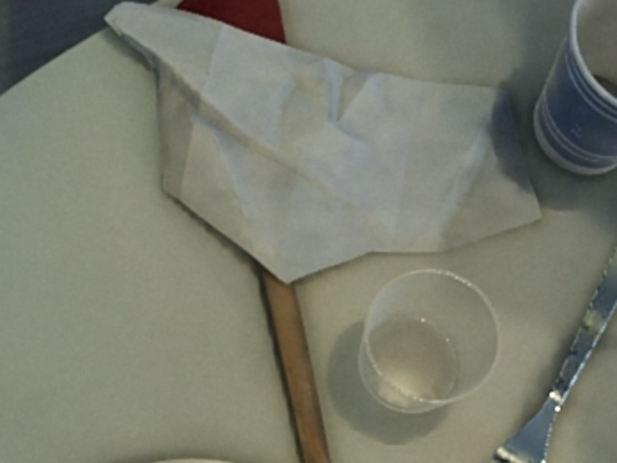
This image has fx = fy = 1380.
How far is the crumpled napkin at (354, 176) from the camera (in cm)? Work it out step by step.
True size ≈ 21.8 cm
Edges: (157, 128), (533, 220)
Size in pixels = sqrt((533 - 157)^2 + (220 - 128)^2) = 387 px
Depth = focal length * true size / size in pixels = 1380 * 21.8 / 387 = 77.7 cm
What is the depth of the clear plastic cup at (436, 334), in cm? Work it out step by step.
True size ≈ 7.5 cm
Edges: (358, 361), (496, 315)
Size in pixels = sqrt((496 - 358)^2 + (361 - 315)^2) = 145 px
Depth = focal length * true size / size in pixels = 1380 * 7.5 / 145 = 71.4 cm
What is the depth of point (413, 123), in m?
0.788
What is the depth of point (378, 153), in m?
0.778
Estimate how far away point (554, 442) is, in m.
0.740
